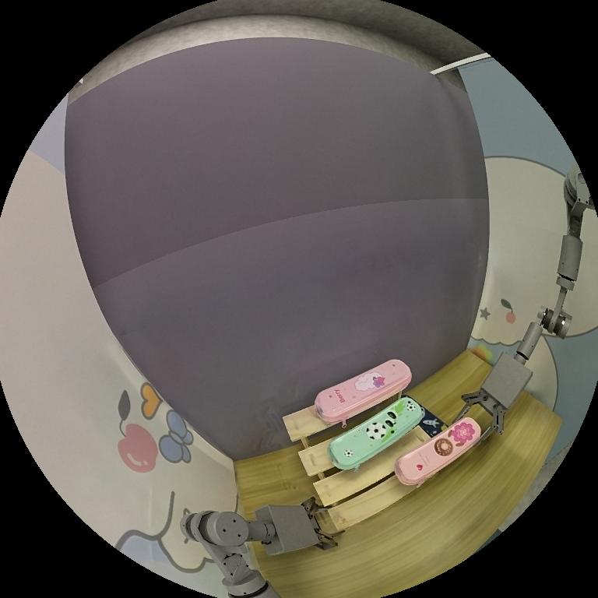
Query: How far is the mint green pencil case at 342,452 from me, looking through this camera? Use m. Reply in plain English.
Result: Its depth is about 0.323 meters.
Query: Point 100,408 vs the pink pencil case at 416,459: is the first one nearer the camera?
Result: yes
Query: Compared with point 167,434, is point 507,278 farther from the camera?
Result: yes
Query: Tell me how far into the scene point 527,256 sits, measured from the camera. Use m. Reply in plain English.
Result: It's 0.376 meters away.
